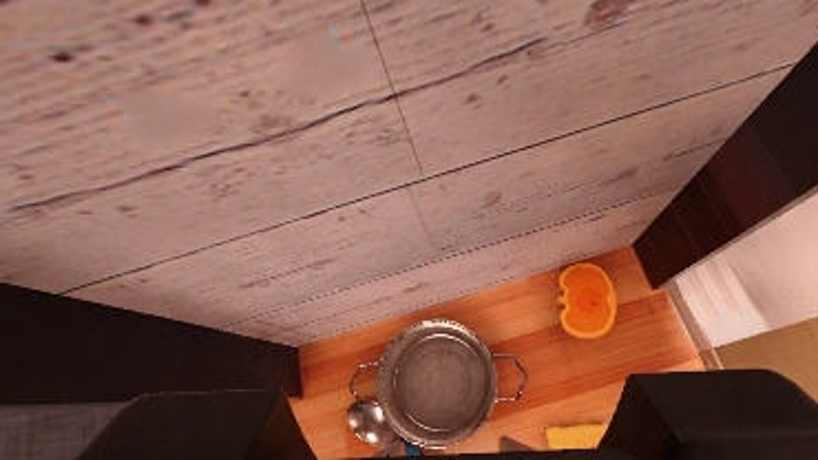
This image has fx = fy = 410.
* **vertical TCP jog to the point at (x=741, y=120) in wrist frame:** up by 10.4 centimeters
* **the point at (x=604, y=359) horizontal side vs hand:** right
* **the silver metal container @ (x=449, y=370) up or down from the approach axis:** down
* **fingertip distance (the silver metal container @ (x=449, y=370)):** 21.6 centimeters
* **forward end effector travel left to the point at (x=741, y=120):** 10.0 centimeters
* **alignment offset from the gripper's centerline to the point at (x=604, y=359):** right by 14.0 centimeters, down by 10.1 centimeters
